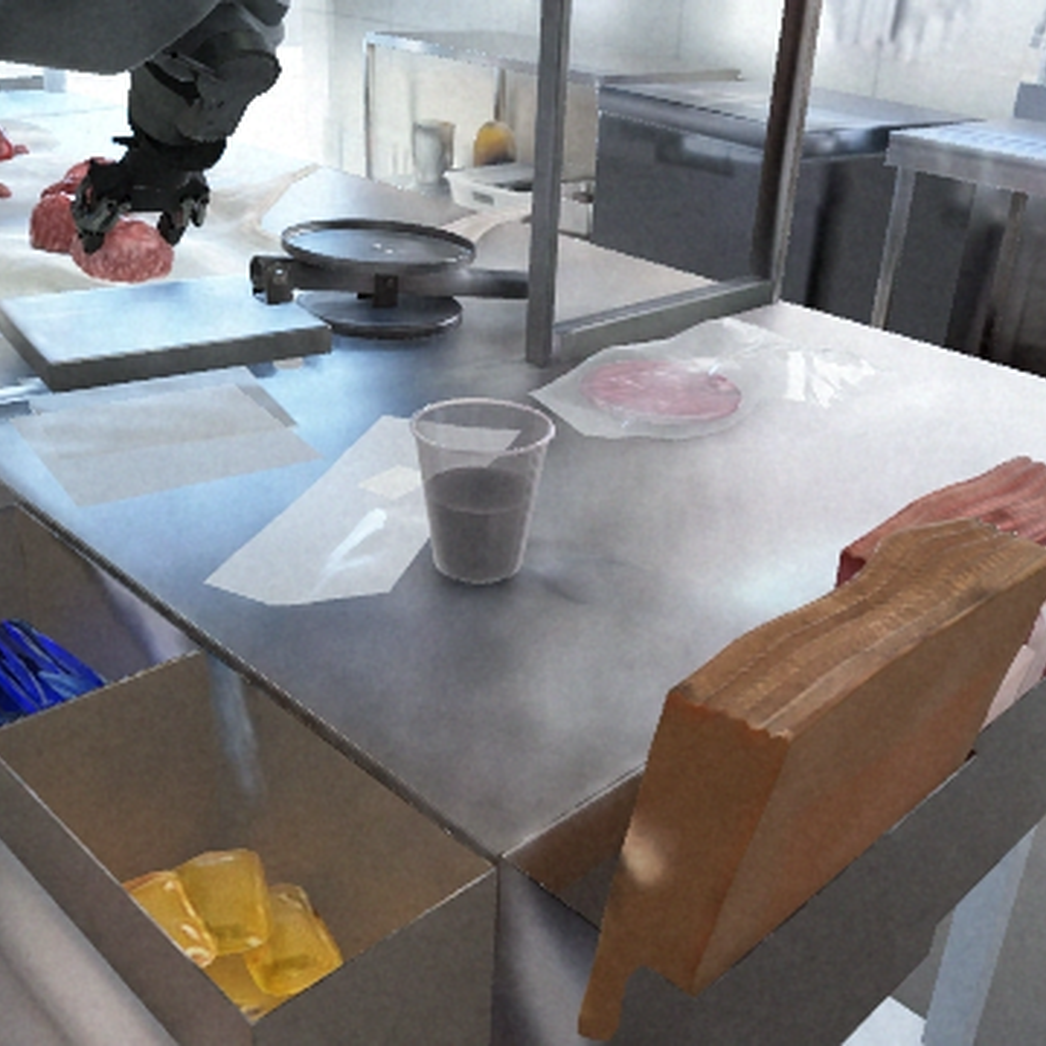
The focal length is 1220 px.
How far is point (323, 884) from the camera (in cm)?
56.3
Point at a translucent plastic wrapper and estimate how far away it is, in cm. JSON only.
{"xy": [358, 541], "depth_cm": 67.1}
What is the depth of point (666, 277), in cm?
123.3
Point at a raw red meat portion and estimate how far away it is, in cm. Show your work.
Pixel: (143, 248)
Endpoints: (69, 251), (173, 251)
Apparent size = 173 - 69 = 104 px
Real size ≈ 8.5 cm
Depth = focal length * real size / apparent size = 1220 * 8.5 / 104 = 99.7 cm
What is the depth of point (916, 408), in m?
0.938
